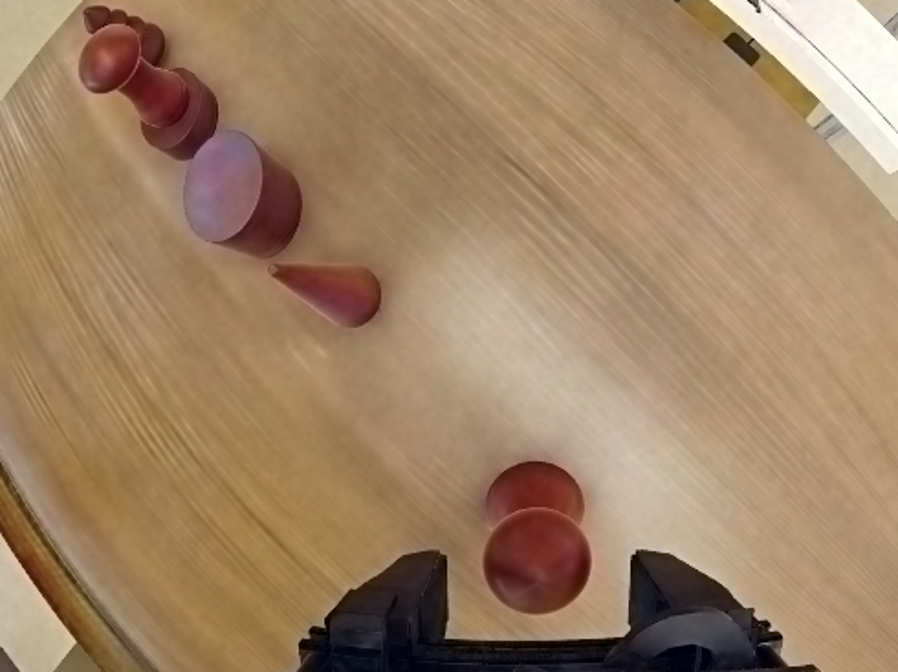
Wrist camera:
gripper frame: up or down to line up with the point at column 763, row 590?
down
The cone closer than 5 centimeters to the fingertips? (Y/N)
N
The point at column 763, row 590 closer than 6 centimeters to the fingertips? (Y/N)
N
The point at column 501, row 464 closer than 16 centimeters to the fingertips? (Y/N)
Y
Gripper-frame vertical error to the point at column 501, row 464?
2.4 centimeters up
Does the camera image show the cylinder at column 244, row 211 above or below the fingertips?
above
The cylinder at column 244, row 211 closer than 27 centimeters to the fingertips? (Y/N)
Y
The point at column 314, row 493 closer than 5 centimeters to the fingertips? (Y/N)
N
